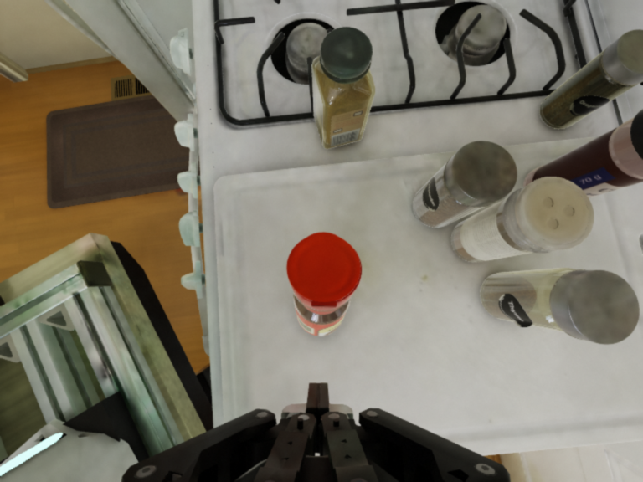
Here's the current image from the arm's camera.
> Report the depth difference of the burner grate at [510, 62] with respect to pixel [440, 305]. Reply in plain English.
The additional distance from the camera to the burner grate at [510, 62], beyond pixel [440, 305], is 50 mm.
> Let me know the depth of pixel [526, 23]. Reply in plain English.
Pixel [526, 23] lies at roughly 377 mm from the camera.
> 900 mm — is pixel [470, 75] closer than that to the camera? Return a boolean.
true
> closer to camera: pixel [219, 412] or the bottle at [335, 102]? Reply in plain English.
Between pixel [219, 412] and the bottle at [335, 102], the one closer to the camera is the bottle at [335, 102].
> Let me check the distance from the burner grate at [510, 62] to pixel [5, 436]. Reply in plain English.
A string stretched from the burner grate at [510, 62] to pixel [5, 436] would measure 786 mm.
> Which one is deeper in the image, pixel [310, 27] or pixel [162, 48]? Reply in plain English.
Ranking pixel [162, 48] and pixel [310, 27] by depth, the farther comes out as pixel [162, 48].
> What's the range from the camera to pixel [5, 436]? Reply in plain English.
Looking through the camera, pixel [5, 436] is about 360 mm away.
